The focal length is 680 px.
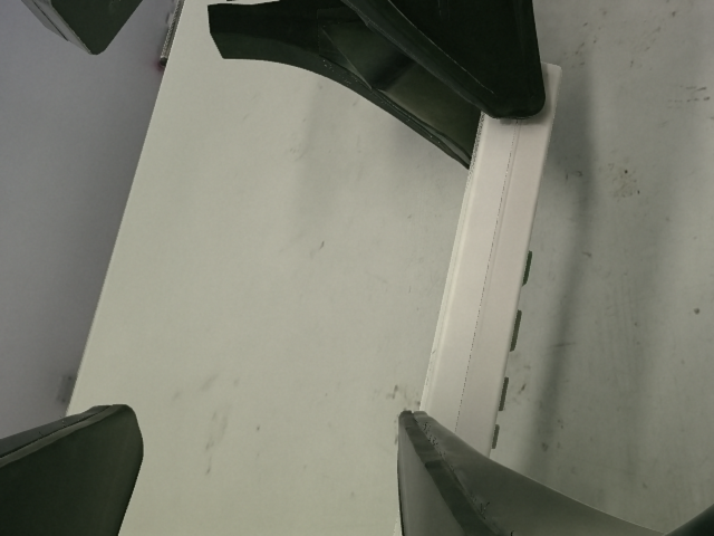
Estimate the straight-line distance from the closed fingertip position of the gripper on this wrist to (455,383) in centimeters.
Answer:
7.3

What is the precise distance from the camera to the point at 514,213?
18.8 cm

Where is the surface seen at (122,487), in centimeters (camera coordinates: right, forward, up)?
(-4.2, 12.1, -3.9)

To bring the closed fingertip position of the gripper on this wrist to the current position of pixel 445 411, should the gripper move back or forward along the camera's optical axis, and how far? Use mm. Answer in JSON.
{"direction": "forward", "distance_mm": 58}

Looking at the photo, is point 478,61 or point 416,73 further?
point 416,73

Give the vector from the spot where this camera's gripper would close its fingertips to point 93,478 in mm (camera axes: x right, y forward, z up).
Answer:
(-24, -15, -9)

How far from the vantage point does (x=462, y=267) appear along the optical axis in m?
0.187

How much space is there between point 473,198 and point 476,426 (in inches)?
2.44

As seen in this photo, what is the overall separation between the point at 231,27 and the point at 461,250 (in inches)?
5.07

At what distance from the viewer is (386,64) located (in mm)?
239

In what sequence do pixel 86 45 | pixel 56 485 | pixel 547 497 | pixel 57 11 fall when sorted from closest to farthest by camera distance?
pixel 547 497, pixel 56 485, pixel 57 11, pixel 86 45

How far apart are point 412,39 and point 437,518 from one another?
5.63 inches

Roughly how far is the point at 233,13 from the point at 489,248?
0.137 metres

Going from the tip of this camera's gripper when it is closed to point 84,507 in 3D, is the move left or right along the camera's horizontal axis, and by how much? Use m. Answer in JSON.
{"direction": "left", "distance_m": 0.025}

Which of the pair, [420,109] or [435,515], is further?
[420,109]

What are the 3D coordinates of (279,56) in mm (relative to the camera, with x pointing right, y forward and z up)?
(-30, 260, 81)

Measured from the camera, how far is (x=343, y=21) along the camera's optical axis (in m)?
0.247

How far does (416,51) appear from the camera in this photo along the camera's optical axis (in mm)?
190

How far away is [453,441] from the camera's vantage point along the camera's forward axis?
9.7 centimetres

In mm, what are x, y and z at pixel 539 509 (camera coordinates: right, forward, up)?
(18, 65, -23)

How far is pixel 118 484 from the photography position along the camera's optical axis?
119 mm

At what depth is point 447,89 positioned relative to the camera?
236 millimetres

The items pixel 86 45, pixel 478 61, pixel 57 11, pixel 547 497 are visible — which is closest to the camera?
pixel 547 497

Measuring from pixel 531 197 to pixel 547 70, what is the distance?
0.038 metres

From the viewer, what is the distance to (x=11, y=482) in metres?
0.083

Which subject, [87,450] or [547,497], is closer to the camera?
[547,497]
